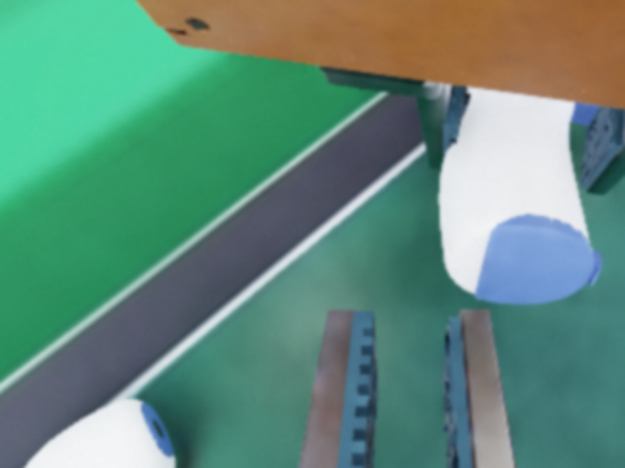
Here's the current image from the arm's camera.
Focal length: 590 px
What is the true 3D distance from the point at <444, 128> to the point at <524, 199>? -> 1.2 in.
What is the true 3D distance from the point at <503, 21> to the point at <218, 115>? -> 10.8 in.
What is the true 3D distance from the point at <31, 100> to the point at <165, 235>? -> 5.2 in.
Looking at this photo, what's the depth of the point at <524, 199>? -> 5.5 in.
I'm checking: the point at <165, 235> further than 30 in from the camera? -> Nope.
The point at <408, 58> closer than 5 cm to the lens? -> Nope.
